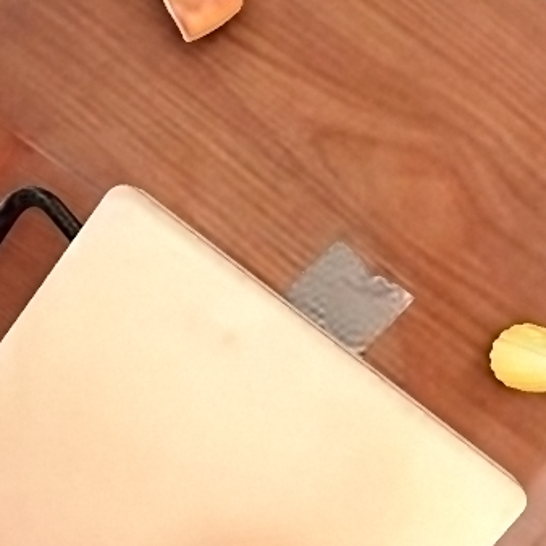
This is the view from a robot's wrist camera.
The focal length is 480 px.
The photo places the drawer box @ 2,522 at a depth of 5.0 inches.
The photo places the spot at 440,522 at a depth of 4.9 inches.
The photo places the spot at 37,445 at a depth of 5.1 inches.
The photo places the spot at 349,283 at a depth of 8.9 inches.
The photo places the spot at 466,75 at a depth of 9.1 inches.
